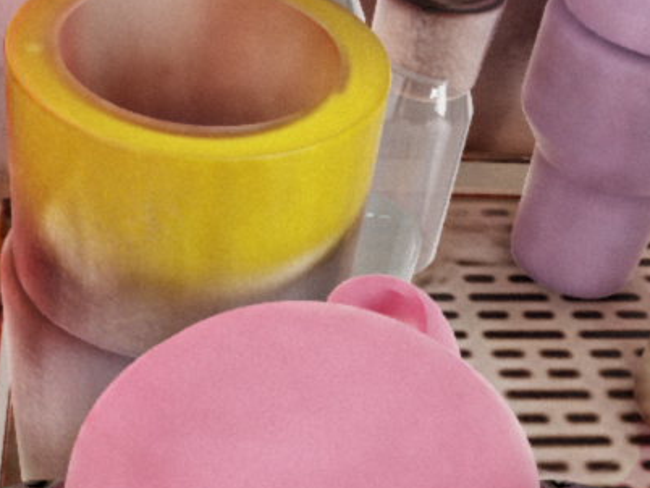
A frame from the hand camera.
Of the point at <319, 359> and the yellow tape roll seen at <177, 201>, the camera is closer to the point at <319, 359>.
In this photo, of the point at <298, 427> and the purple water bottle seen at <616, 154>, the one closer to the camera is the point at <298, 427>.
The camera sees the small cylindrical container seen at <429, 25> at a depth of 44 centimeters.
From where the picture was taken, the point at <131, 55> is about 34 centimeters away.
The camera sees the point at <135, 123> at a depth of 27 centimeters.
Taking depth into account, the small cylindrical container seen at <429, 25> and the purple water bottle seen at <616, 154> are 10 centimeters apart.
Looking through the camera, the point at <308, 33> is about 33 centimeters away.
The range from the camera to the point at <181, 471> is 15 centimeters.
